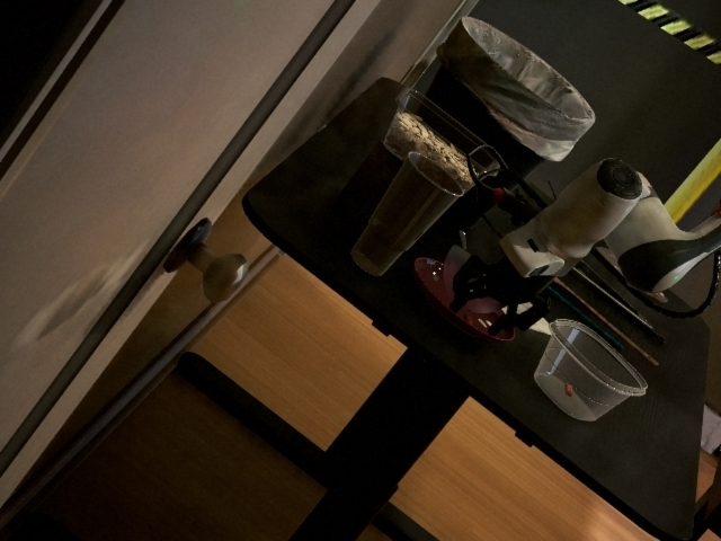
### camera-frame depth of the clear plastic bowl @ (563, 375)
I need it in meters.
2.95 m.

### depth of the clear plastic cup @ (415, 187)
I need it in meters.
2.85 m.

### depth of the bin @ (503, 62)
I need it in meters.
3.48 m.

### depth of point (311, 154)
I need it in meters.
3.21 m.

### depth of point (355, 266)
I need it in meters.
2.91 m.

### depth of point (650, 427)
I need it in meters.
3.17 m.

